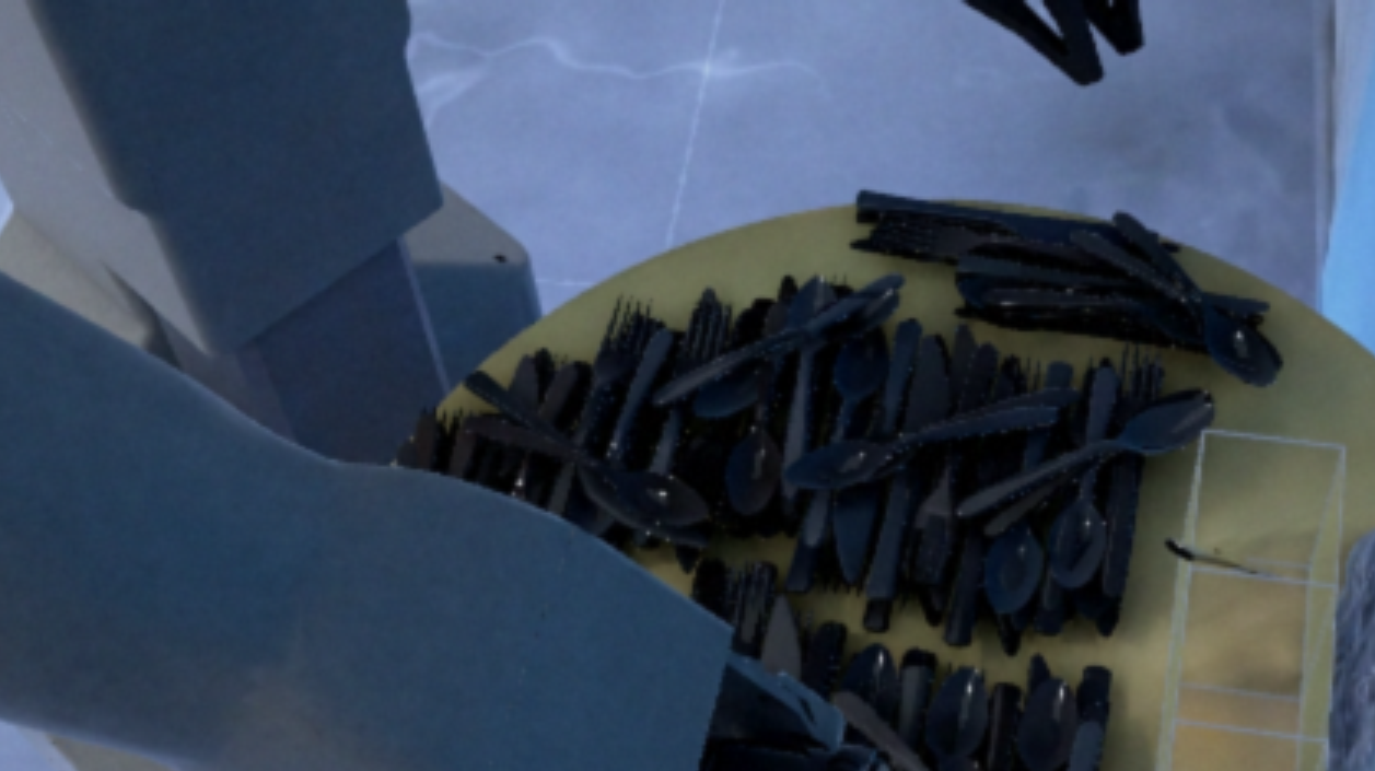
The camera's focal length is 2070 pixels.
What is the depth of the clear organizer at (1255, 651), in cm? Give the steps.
True span ≈ 7.3 cm
Edge pixels: (1161, 709), (1328, 727)
Span in pixels = √((1328 − 1161)² + (727 − 709)²) = 168 px
Depth = focal length × true span ÷ span in pixels = 2070 × 7.3 ÷ 168 = 89.9 cm
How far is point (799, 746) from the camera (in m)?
0.614
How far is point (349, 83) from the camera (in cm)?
107.5
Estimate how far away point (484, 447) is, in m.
1.040
